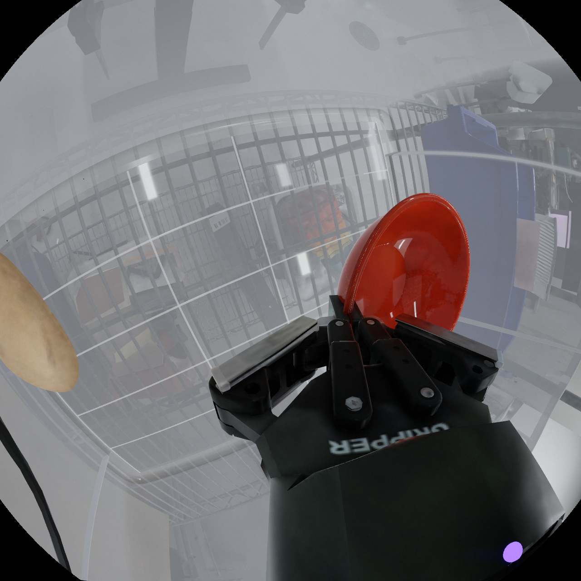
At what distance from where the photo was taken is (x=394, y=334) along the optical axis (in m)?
0.118

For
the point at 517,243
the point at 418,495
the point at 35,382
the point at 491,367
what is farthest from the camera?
the point at 517,243

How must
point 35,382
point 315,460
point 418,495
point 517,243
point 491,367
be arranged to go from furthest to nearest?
point 517,243
point 35,382
point 491,367
point 315,460
point 418,495

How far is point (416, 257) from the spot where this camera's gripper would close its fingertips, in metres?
0.110

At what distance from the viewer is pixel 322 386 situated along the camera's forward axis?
0.276ft

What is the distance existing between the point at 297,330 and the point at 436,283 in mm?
185

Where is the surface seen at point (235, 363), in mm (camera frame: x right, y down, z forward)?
(-20, 27, 87)

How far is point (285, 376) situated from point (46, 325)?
175 mm

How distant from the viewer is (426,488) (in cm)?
2.6

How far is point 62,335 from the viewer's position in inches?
5.13

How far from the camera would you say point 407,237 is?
0.203 m

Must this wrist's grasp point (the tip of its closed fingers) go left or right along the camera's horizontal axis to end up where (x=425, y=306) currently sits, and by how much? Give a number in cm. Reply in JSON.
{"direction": "right", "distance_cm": 10.6}

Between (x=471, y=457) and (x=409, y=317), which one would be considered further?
(x=409, y=317)

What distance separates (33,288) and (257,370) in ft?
0.619

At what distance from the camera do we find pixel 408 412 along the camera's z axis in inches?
2.68

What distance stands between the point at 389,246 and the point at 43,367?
29.8 cm

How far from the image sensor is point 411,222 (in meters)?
0.188

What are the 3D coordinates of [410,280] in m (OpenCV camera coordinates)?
(0.120, -0.010, 0.227)

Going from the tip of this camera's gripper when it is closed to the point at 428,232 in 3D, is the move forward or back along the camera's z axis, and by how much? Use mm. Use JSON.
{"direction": "forward", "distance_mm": 27}

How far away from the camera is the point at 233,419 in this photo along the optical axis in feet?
0.262

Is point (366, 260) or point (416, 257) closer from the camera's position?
point (366, 260)

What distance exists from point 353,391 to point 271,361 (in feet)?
0.118

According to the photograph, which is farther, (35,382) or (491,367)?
(35,382)

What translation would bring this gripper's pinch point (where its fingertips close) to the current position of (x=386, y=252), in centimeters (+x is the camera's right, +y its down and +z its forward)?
(5.1, -4.6, 3.7)

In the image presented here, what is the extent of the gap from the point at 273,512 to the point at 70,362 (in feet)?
0.609

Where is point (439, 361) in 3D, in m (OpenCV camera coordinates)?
(0.071, 0.034, 0.099)

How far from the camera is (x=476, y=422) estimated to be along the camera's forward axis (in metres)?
0.057
